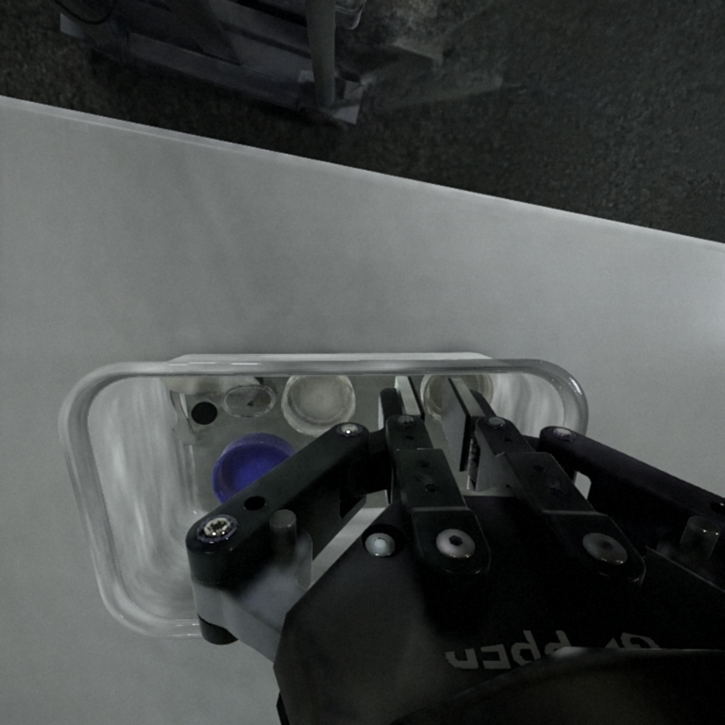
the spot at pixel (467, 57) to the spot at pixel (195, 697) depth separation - 66.8 cm.
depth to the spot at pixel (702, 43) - 93.4 cm.
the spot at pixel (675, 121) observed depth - 98.5 cm.
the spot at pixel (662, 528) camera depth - 9.3 cm.
